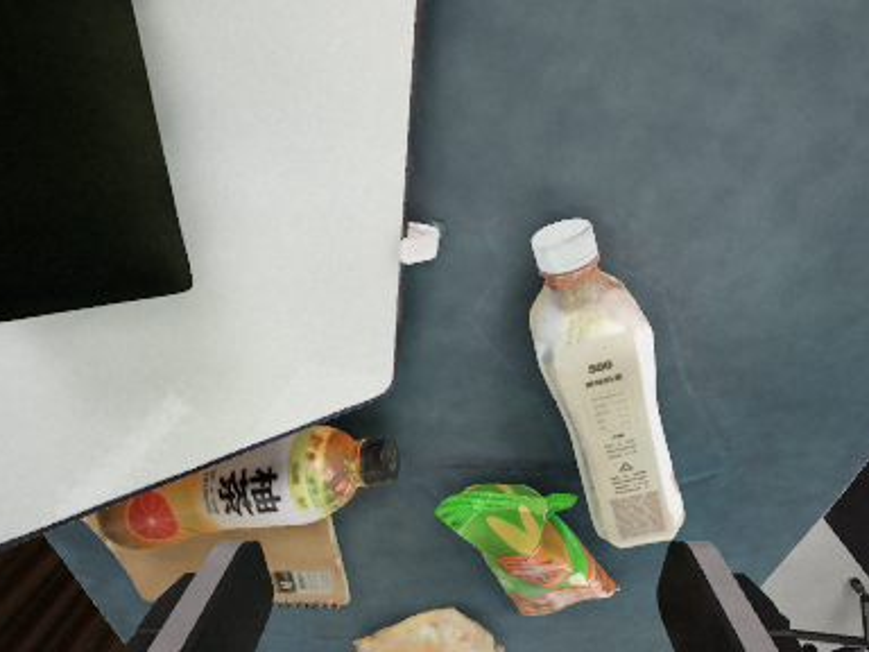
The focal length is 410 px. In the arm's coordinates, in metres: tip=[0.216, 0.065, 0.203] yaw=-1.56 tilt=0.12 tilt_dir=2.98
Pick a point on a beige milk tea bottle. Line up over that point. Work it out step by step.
Beige milk tea bottle: pixel (625, 485)
Going straight down, the gripper lands at: (474, 259)
Error right in the picture ≈ 0.093 m
Error up in the picture ≈ -0.122 m
Picture right, in the arm's axes = (cos(yaw), sin(yaw)) = (cos(-1.56), sin(-1.56)) = (0.011, -1.000)
Picture up, in the arm's axes = (-sin(yaw), cos(yaw)) = (1.000, 0.011)
Move = error right × picture right + error up × picture up = 0.093 × (0.011, -1.000) + (-0.122) × (1.000, 0.011) = (-0.121, -0.094) m
Goal = tip + move = (0.216, 0.065) + (-0.121, -0.094) = (0.095, -0.029) m
Length of the move = √((-0.121)² + (-0.094)²) = 0.153 m
Lined up to begin with (within 0.02 m)? 0.153 ≥ 0.02, so no
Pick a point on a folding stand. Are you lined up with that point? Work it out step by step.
Folding stand: pixel (419, 250)
Going straight down, the gripper lands at: (474, 259)
Error right in the picture ≈ -0.027 m
Error up in the picture ≈ 0.017 m
Picture right, in the arm's axes = (cos(yaw), sin(yaw)) = (cos(-1.56), sin(-1.56)) = (0.011, -1.000)
Picture up, in the arm's axes = (-sin(yaw), cos(yaw)) = (1.000, 0.011)
Move = error right × picture right + error up × picture up = -0.027 × (0.011, -1.000) + 0.017 × (1.000, 0.011) = (0.017, 0.027) m
Goal = tip + move = (0.216, 0.065) + (0.017, 0.027) = (0.233, 0.092) m
Length of the move = √(0.017² + 0.027²) = 0.032 m
Lined up (within 0.02 m)? 0.032 ≥ 0.02, so no
